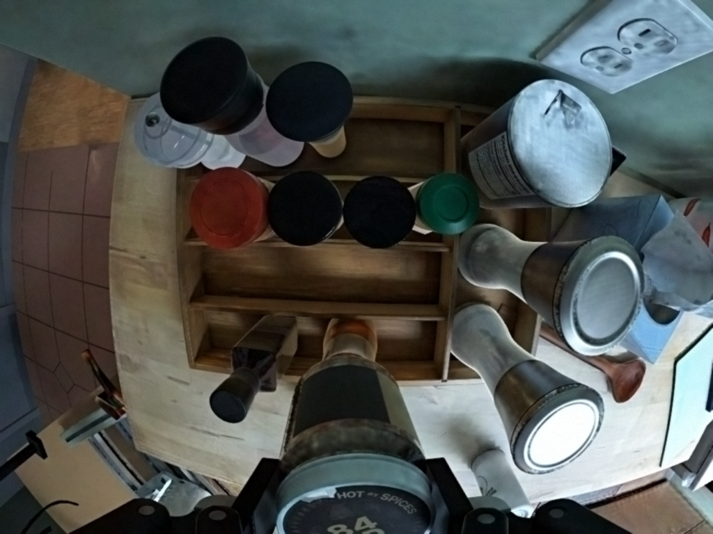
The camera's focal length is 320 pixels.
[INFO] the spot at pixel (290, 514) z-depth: 7.6 centimeters
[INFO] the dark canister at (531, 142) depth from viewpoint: 16.7 centimeters
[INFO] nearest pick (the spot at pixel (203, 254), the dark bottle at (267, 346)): the dark bottle at (267, 346)
